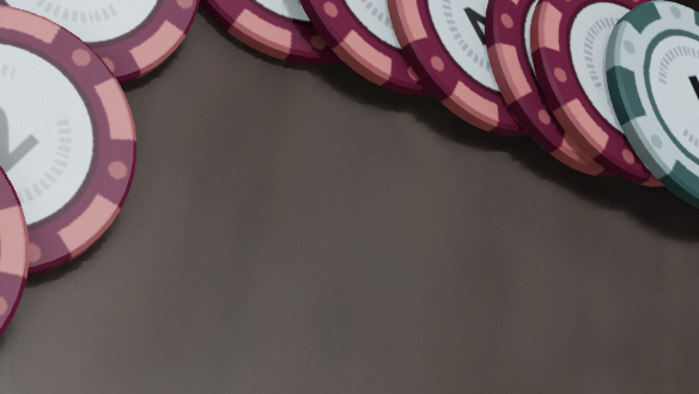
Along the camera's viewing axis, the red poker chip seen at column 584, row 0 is 24.5 centimeters out.
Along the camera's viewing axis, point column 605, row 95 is 23.7 centimeters out.
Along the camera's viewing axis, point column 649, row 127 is 23.5 centimeters out.
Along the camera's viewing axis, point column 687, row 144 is 23.9 centimeters out.
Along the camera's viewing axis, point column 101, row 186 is 19.6 centimeters out.
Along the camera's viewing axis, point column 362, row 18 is 22.6 centimeters out.
